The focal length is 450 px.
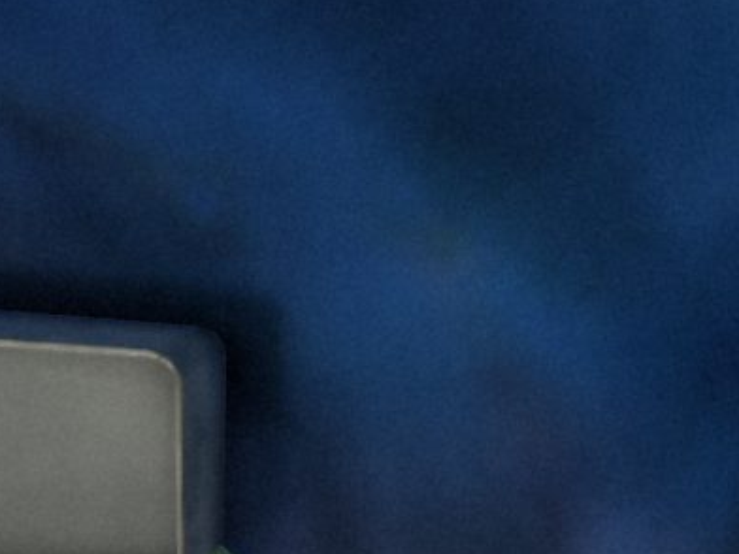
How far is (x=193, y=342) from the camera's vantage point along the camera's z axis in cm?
11.5

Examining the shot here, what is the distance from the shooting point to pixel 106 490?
0.132m

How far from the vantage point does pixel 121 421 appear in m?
0.130

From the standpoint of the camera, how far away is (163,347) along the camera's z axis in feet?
0.350

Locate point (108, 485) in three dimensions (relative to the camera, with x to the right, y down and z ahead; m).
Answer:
(-0.063, 0.058, 0.132)

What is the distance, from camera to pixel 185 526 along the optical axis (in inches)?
4.27

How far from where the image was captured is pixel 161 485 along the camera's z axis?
0.427 ft

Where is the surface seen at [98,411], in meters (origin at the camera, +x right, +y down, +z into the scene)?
(-0.063, 0.037, 0.130)

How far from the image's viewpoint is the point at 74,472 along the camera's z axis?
0.132 m

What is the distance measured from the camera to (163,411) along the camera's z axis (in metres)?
0.128

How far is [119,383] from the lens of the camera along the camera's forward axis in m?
0.129

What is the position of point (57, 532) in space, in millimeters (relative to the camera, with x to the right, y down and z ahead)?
(-77, 71, 135)
